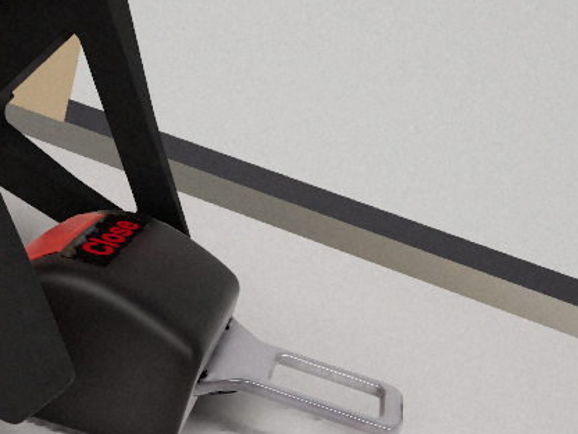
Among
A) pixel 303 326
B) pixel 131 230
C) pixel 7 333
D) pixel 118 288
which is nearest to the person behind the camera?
pixel 7 333

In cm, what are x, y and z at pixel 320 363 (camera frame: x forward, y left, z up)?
(19.0, -0.7, -3.2)

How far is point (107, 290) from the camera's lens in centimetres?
16.0

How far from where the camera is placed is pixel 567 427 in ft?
0.755

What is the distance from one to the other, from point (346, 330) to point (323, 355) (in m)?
0.021

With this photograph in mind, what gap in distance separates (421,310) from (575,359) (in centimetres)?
5.0

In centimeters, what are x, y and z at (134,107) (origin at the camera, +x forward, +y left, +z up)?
(20.8, 3.7, 2.6)

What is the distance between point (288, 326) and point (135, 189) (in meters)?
0.059

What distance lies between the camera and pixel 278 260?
0.284 meters

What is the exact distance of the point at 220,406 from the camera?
0.626 ft

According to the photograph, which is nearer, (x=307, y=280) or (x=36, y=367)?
(x=36, y=367)

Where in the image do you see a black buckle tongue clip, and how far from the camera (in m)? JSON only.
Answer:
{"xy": [128, 290], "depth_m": 0.162}

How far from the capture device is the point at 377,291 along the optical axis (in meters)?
0.283

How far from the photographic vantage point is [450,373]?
0.790ft

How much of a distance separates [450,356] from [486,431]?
3.8 centimetres

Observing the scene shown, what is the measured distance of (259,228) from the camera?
307mm

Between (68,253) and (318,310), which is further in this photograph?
(318,310)

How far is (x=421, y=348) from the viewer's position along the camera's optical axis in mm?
251
